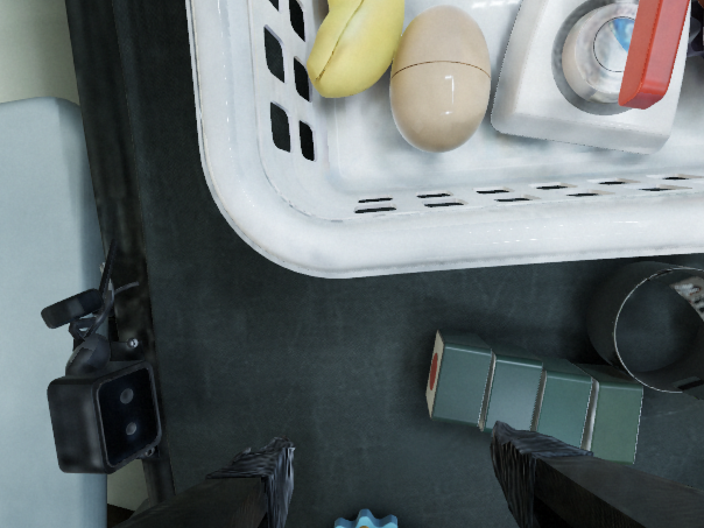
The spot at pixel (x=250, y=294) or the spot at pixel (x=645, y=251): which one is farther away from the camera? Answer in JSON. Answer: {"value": "spot at pixel (x=250, y=294)"}
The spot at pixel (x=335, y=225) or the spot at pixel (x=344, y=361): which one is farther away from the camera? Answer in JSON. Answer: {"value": "spot at pixel (x=344, y=361)"}
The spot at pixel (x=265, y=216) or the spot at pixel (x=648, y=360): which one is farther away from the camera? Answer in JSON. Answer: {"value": "spot at pixel (x=648, y=360)"}
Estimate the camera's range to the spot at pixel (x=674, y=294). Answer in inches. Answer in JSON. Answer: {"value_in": 10.8}
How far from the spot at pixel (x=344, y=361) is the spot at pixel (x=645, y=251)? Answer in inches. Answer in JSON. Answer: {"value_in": 6.2}
